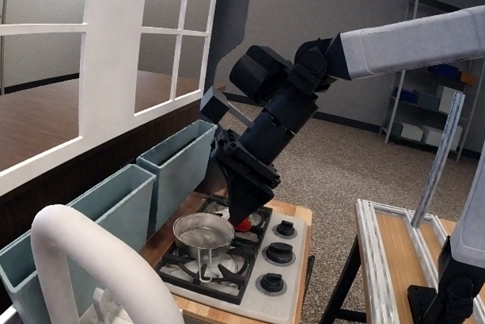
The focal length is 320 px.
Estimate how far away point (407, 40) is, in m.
0.311
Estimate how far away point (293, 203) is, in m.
1.860
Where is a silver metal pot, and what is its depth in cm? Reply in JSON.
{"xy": [204, 233], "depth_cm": 52.5}
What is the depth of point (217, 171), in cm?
69.4
